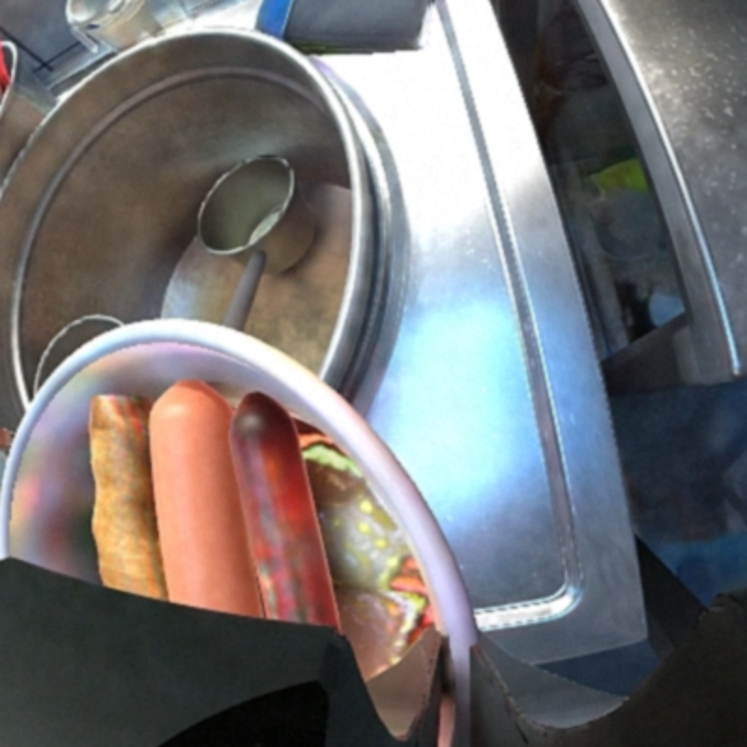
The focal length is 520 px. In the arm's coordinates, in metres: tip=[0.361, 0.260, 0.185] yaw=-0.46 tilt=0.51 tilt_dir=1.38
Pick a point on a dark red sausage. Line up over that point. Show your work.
Dark red sausage: pixel (292, 530)
Spot straight below the gripper: (492, 493)
Offset right in the image: about -0.038 m
Offset up in the image: about 0.020 m, ignoring height (the point only appears below the landing spot because of the viewpoint)
Image right, in the arm's axes = (cos(yaw), sin(yaw)) = (cos(-0.46), sin(-0.46)) = (0.896, -0.444)
Image up, in the arm's axes = (-sin(yaw), cos(yaw)) = (0.444, 0.896)
Move = offset right * image right + offset up * image up = -0.038 * (0.896, -0.444) + 0.020 * (0.444, 0.896) = (-0.025, 0.035) m
Target = tip + move = (0.361, 0.260) + (-0.025, 0.035) = (0.336, 0.295) m
Distance to move = sqrt((-0.025)^2 + 0.035^2) = 0.043 m
Already lined up (within 0.02 m)? 0.043 >= 0.02, so no
